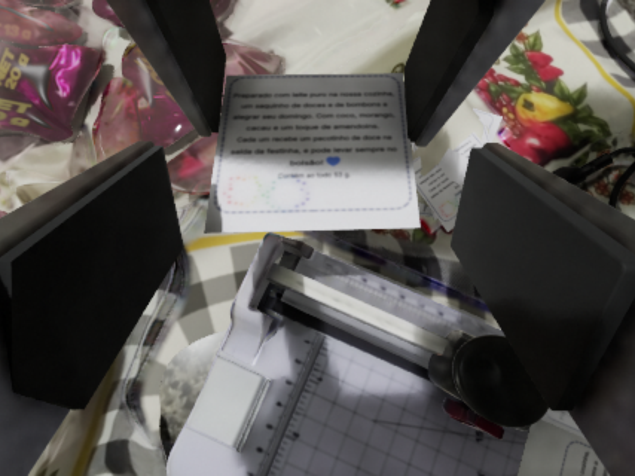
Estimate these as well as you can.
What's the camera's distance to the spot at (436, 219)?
~25.5 cm
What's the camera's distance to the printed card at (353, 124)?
~11.8 cm
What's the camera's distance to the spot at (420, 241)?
~25.0 cm
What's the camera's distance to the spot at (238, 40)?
~28.8 cm
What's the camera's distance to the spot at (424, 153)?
~26.0 cm
